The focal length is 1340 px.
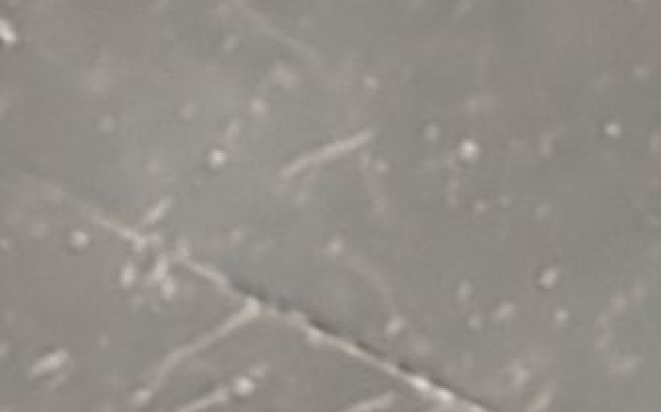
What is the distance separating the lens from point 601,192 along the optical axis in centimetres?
22.8

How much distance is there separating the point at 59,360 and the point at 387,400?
5.6 centimetres

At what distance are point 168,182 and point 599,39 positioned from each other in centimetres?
7.6

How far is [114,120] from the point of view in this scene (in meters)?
0.22

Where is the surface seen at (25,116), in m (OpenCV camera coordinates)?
(-0.051, -0.015, 0.221)

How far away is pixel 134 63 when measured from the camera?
0.723 ft

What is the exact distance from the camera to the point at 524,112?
0.23 meters

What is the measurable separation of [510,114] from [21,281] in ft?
0.28

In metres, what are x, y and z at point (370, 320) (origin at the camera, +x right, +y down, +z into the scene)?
(0.007, 0.019, 0.230)

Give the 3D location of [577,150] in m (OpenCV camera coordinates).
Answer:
(0.041, -0.009, 0.227)

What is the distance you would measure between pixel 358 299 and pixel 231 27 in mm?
51

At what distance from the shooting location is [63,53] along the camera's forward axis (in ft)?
0.72

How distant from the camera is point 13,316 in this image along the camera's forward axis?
0.741 ft

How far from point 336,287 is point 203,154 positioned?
1.26 inches

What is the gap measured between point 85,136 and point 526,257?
7.7cm

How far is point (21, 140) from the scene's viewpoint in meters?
0.22

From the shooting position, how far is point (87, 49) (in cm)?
22.0

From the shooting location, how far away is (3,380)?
0.23 metres
